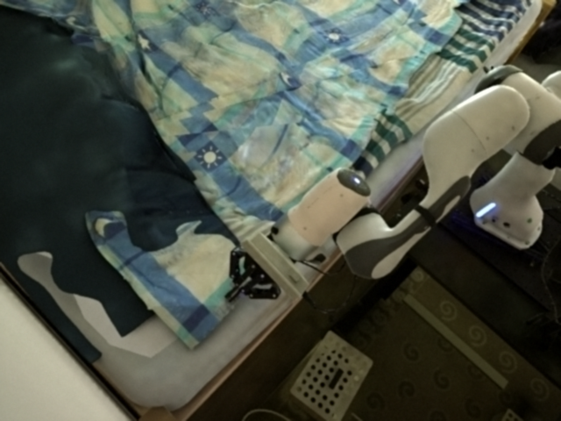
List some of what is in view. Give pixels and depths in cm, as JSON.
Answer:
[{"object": "white crate", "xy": [334, 354], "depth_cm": 187.7}]

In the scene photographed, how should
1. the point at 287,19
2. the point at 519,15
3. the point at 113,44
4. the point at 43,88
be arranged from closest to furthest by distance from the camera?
the point at 43,88 → the point at 113,44 → the point at 287,19 → the point at 519,15

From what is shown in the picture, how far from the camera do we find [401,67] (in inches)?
54.62

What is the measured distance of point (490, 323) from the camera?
1259 mm

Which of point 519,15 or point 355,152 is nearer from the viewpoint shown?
point 355,152

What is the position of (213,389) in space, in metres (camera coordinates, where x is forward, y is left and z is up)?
(1.110, 0.163, -0.436)

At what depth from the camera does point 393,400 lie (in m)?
1.968

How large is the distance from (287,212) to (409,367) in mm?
1526

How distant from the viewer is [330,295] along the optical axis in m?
2.188

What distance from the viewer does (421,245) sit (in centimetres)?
136.0

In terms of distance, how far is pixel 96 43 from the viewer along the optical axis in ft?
3.722

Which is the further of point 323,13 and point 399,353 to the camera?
point 399,353

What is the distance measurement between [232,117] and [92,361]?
670 mm

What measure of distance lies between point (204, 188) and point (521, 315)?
948 millimetres

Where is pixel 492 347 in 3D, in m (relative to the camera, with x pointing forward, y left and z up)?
(2.153, -0.999, -0.647)

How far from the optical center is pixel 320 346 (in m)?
1.888

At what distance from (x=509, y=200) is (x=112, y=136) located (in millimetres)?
1054

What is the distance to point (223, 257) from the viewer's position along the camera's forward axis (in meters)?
0.974
